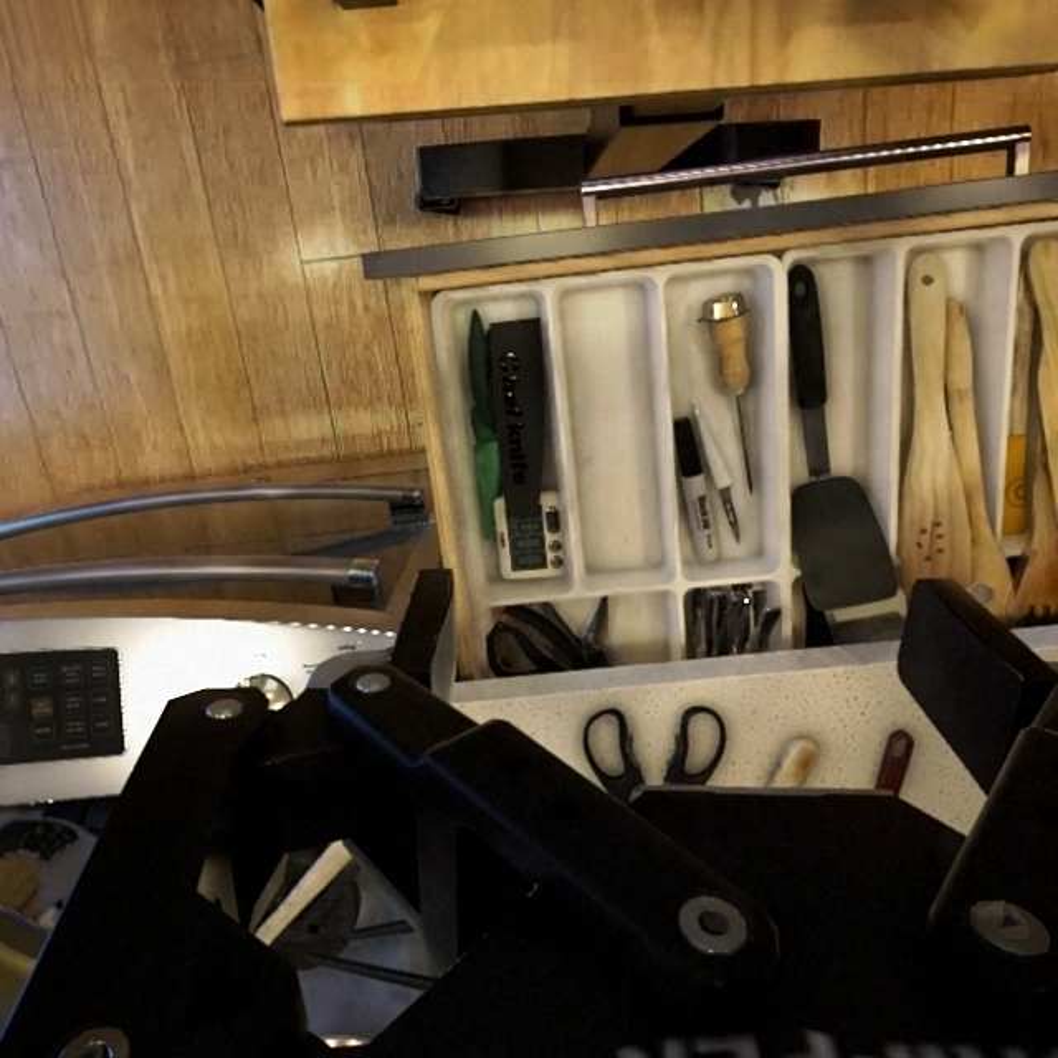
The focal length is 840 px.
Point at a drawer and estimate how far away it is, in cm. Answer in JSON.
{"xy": [948, 207], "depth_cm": 60.1}
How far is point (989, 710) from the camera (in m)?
0.131
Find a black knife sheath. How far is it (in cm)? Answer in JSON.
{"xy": [516, 371], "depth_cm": 73.5}
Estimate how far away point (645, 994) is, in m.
0.073
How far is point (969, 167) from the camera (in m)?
1.385
